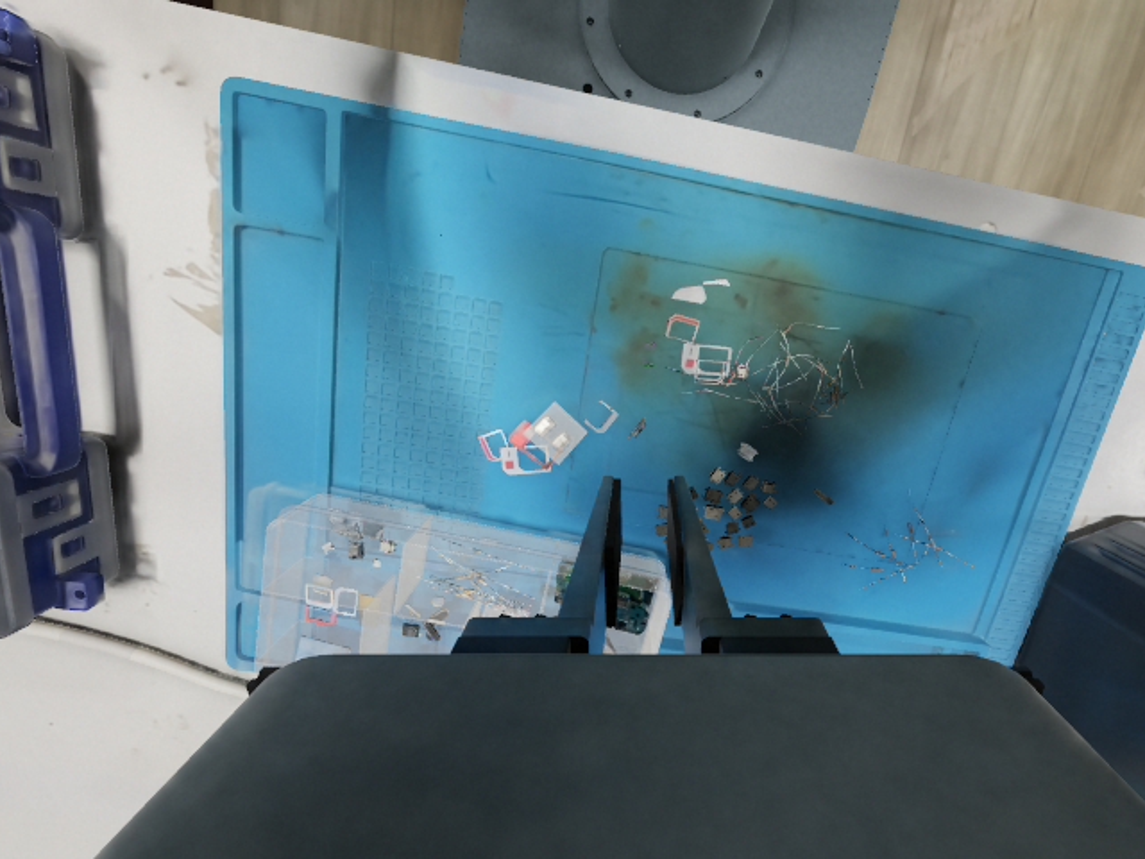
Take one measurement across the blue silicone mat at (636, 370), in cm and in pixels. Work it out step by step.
Actual size ≈ 46.4 cm
Edges: (224, 375), (1130, 366)
Size in the image = √((1130 - 224)² + (375 - 366)²) = 906 px
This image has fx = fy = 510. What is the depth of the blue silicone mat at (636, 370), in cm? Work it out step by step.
Distance = focal length × actual size / size in the image = 510 × 46.4 / 906 = 26.1 cm
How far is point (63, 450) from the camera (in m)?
0.223
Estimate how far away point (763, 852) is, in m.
0.063
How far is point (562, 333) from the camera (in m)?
0.254
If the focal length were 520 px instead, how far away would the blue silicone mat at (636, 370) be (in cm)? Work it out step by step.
Distance = focal length × actual size / size in the image = 520 × 46.4 / 906 = 26.6 cm
